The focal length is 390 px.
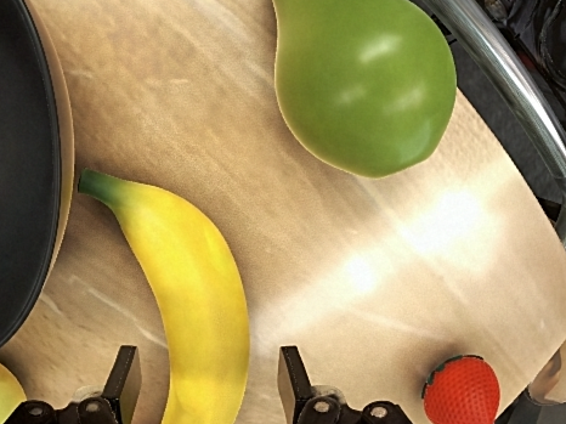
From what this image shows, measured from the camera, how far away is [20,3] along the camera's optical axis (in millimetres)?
77

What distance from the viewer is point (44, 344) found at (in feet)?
0.556

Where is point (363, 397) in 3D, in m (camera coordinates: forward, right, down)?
(0.212, 0.050, 0.108)

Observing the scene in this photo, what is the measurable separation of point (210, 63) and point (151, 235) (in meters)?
0.074

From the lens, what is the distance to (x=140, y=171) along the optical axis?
157 mm

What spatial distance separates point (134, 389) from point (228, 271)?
2.47 inches

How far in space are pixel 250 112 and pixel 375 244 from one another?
0.086m

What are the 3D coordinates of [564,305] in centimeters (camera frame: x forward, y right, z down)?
(23.2, 20.5, 7.2)

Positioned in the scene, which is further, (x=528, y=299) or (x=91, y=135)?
(x=528, y=299)

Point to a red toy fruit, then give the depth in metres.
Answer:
[456,401], 0.181 metres

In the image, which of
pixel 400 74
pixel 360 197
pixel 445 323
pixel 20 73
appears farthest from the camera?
pixel 445 323

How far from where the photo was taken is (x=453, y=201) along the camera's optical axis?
18.9 centimetres

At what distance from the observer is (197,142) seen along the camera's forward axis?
6.26 inches

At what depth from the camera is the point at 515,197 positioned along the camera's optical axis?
0.198 meters

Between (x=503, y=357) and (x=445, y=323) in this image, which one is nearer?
(x=445, y=323)

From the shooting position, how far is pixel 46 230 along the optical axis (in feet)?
0.426

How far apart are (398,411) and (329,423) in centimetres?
2.4

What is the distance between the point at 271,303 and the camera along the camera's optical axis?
184 mm

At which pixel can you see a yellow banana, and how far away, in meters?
(214, 377), 0.149 meters
